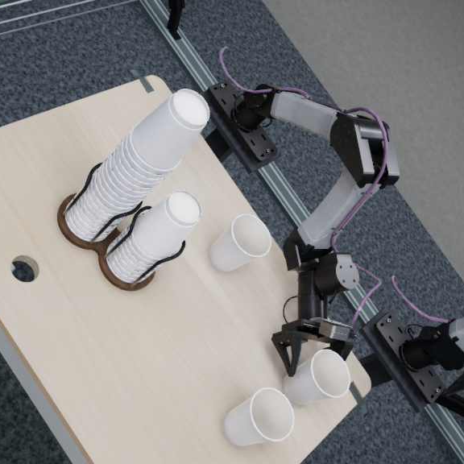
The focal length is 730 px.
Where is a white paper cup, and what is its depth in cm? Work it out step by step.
Position in the image: (222, 253)
Edges: (207, 255), (267, 228)
Span in the image = √((267 - 207)² + (255 - 228)²) = 66 px
Physical span ≈ 12.8 cm
Depth = focal length · physical span / span in the image = 730 · 12.8 / 66 = 141.6 cm
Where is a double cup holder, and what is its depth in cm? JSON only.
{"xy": [71, 238], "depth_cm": 127.0}
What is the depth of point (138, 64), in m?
2.578
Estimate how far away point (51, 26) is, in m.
2.449
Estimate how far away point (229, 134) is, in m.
1.602
